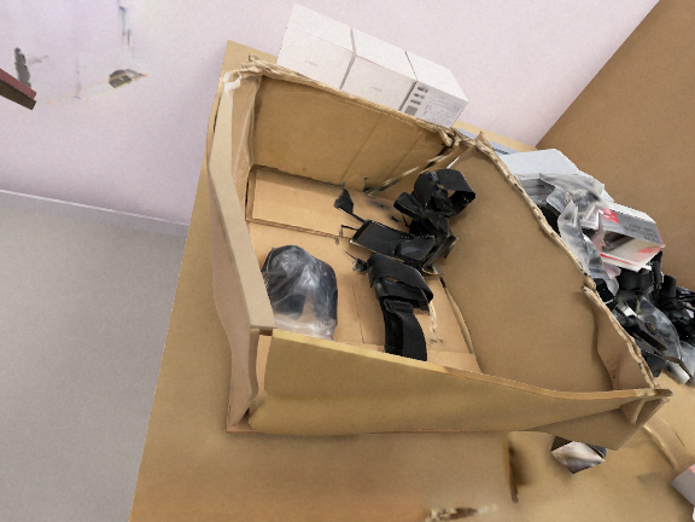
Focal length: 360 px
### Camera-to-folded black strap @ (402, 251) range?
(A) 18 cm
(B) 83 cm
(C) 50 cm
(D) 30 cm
(C)

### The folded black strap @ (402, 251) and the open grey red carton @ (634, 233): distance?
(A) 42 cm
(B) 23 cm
(A)

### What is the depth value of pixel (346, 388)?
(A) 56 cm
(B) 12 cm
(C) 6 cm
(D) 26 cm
(D)

